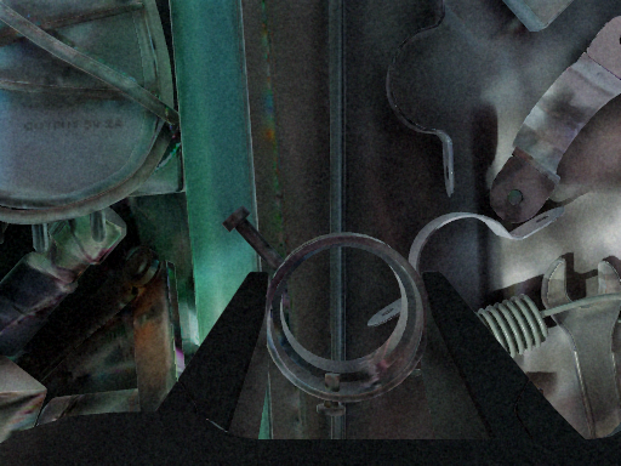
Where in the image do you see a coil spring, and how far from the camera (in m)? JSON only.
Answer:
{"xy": [524, 322], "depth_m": 0.231}

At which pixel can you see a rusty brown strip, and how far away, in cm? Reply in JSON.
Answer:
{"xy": [154, 319], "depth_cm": 22.3}

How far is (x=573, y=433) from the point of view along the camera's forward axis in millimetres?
101

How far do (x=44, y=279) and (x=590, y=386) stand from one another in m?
0.191

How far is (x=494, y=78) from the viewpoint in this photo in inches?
9.53

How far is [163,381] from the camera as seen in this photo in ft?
0.695

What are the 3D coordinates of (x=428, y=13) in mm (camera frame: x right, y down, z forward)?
(41, -76, 240)

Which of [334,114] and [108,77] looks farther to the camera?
[334,114]

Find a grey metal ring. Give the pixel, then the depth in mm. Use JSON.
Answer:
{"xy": [359, 375], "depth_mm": 143}

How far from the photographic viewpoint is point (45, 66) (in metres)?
0.190

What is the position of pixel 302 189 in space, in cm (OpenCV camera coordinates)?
(-0.3, -1.5, 24.7)

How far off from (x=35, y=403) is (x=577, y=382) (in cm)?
18.6

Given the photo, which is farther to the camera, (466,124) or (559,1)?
(466,124)

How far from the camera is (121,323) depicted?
0.795 ft

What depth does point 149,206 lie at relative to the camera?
24.0 centimetres

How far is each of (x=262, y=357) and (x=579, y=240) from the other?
16.0cm

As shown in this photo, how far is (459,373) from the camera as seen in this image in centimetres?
11.4

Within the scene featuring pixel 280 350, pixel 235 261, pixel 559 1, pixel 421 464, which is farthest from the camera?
pixel 559 1

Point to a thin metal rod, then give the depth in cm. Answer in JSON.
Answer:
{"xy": [337, 41], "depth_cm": 23.3}

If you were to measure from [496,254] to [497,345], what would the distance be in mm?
134

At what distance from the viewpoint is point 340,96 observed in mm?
235
